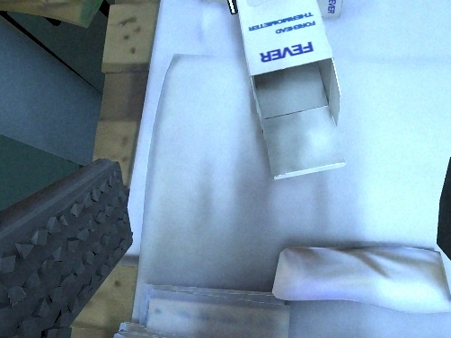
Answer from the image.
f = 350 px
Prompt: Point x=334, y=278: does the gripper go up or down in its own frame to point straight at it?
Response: For pointing at point x=334, y=278, the required vertical shift in the gripper frame is down.

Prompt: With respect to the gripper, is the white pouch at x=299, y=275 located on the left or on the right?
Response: In the photo, the white pouch at x=299, y=275 is found to the right of the gripper.

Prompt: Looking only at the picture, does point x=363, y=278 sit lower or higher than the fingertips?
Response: In the picture, point x=363, y=278 appears lower than the fingertips.

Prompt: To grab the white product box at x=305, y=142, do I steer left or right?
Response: To line up with the white product box at x=305, y=142, the gripper must shift right.

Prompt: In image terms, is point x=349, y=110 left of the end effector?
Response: Nope

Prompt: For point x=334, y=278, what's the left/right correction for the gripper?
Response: The sideways correction needed to align the end effector with point x=334, y=278 is 2.1in to the right.

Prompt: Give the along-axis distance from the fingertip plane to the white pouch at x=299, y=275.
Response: For the fingertips to be even with the white pouch at x=299, y=275, the arm must advance 6.7in.

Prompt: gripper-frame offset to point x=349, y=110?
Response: The TCP reaches point x=349, y=110 after a tool-frame translation of 2.9in to the right, 0.7in down and 10.9in forward.

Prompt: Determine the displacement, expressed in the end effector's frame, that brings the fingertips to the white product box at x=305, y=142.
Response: The TCP reaches the white product box at x=305, y=142 after a tool-frame translation of 0.7in to the right, 0.5in down and 4.9in forward.

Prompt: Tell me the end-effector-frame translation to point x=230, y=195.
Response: The hand-frame displacement from the fingertips to point x=230, y=195 is 1.8in to the left, 3.8in down and 9.3in forward.

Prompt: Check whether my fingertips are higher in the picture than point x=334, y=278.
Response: Yep.

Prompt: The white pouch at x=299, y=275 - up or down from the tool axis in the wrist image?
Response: For pointing at the white pouch at x=299, y=275, the required shift in the wrist image is down.

